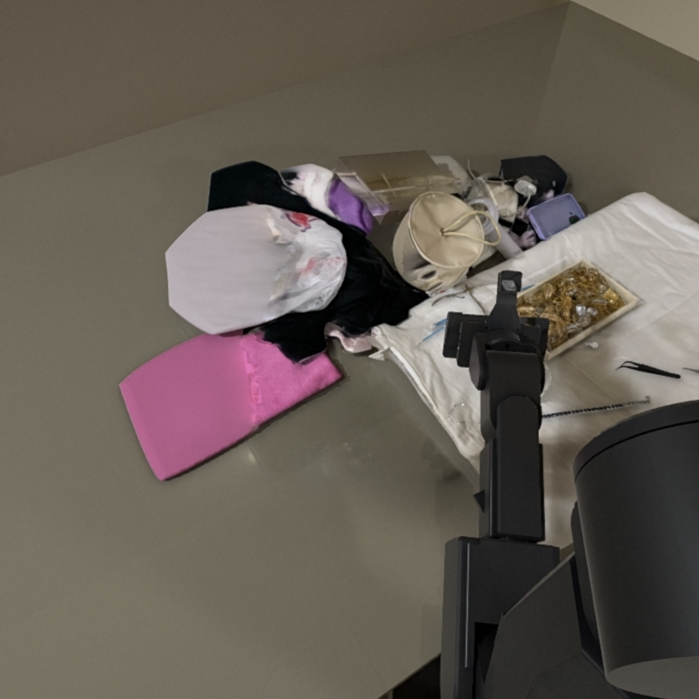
What depth does the camera see the white plastic bag located at (306, 261) at (centimeters)?
It's about 94.9 centimeters away.
Of the two, the pink towel located at (170, 407) and the purple cloth located at (350, 214), which one is farther back?
The purple cloth, it's more distant.
Please determine how far apart the white plastic bag located at (306, 261) and the pink towel located at (170, 407) are. Answer in centimeters.
Roughly 32.4 centimeters.
How much distance separates the camera from the round beige bag located at (425, 263) (centimeters)?
92.2 centimeters from the camera.
Quick one: depth of the lilac shallow case located at (552, 209) (centimeters)?
It's 113.4 centimeters away.
Compared to the point at (88, 238), how much farther from the lens is the point at (113, 151) (centimeters)?
That's about 19.1 centimeters.
Estimate the camera's range to the cream jewellery tray located at (622, 291). Answer in centimeters.
About 98.7 centimeters from the camera.
